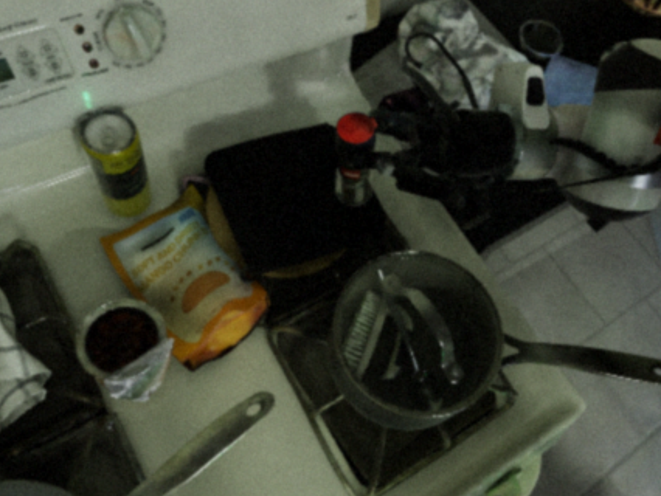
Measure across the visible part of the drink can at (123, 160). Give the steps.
Physical span ≈ 5.7 cm
Endpoints: (91, 171), (144, 154)
Span in the image = √((144 - 91)² + (171 - 154)²) = 56 px
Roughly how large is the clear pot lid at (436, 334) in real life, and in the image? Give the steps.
Physical span ≈ 16.9 cm
Endpoints: (333, 334), (504, 334)
Span in the image = 504 - 333 = 171 px
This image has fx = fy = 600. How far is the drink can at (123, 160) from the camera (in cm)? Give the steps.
Depth = focal length × physical span / span in the image = 600 × 5.7 / 56 = 61.1 cm
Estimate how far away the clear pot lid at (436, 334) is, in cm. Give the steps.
Depth = focal length × physical span / span in the image = 600 × 16.9 / 171 = 59.3 cm
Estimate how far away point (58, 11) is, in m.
0.536
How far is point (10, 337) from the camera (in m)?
0.555
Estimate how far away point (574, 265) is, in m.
1.883
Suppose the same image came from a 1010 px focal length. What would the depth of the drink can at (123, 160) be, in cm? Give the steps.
Depth = focal length × physical span / span in the image = 1010 × 5.7 / 56 = 102.8 cm
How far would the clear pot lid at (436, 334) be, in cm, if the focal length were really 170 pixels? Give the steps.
Depth = focal length × physical span / span in the image = 170 × 16.9 / 171 = 16.8 cm
